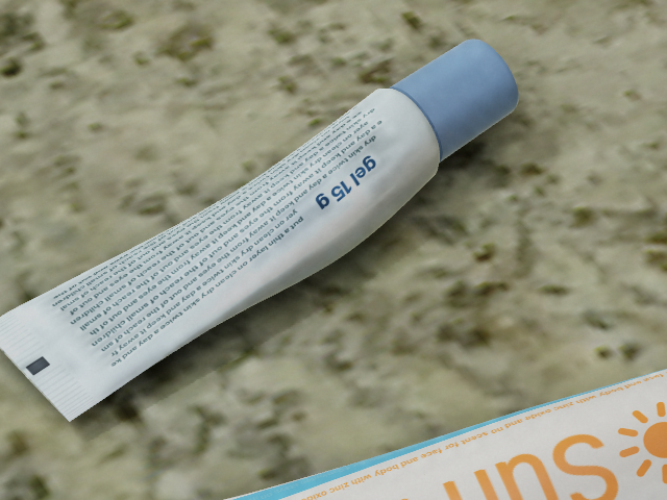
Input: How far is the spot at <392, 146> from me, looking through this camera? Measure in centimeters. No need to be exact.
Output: 56 centimeters
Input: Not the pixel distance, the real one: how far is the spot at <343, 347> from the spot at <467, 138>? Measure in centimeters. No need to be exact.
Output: 5 centimeters
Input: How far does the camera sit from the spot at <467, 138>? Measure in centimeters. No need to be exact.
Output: 58 centimeters
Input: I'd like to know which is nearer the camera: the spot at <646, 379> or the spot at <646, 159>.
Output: the spot at <646, 379>
